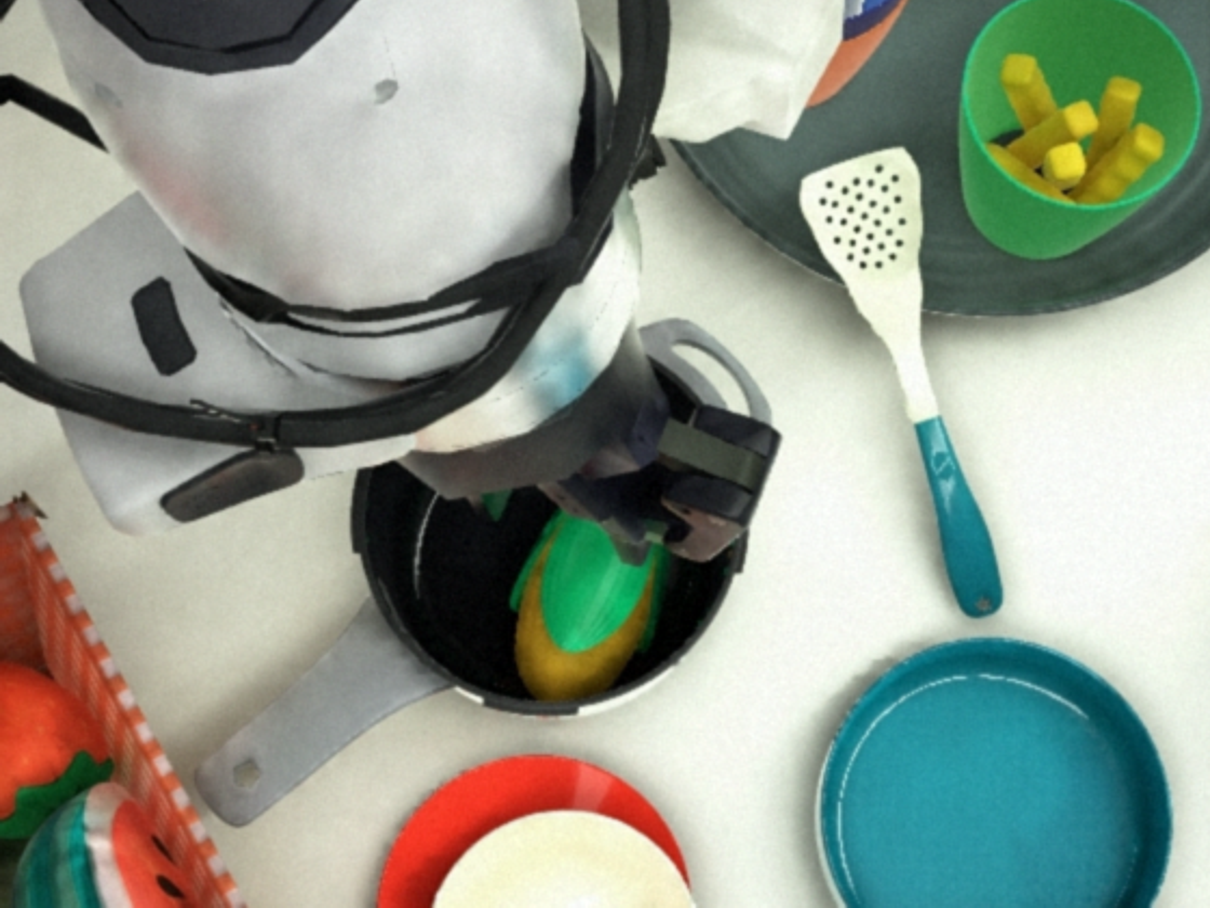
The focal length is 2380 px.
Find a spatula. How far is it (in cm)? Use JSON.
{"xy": [953, 498], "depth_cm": 78.6}
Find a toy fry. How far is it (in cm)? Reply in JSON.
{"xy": [1064, 128], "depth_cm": 78.6}
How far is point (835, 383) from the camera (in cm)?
81.5
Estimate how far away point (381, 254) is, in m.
0.417
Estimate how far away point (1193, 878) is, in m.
0.783
